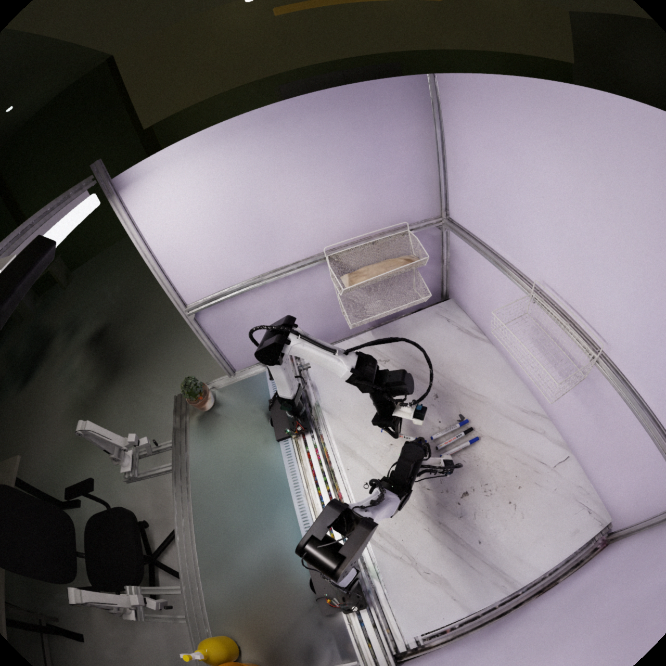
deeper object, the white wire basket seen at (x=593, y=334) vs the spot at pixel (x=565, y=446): spot at pixel (x=565, y=446)
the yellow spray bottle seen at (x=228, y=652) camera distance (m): 0.489
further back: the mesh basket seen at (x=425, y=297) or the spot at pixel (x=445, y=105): mesh basket seen at (x=425, y=297)
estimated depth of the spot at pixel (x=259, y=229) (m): 0.922
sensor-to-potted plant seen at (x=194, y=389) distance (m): 1.112
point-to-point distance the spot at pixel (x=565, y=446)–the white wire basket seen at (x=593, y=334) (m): 0.449
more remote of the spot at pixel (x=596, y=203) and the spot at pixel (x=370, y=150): spot at pixel (x=370, y=150)
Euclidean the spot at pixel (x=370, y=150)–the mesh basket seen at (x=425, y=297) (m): 0.551
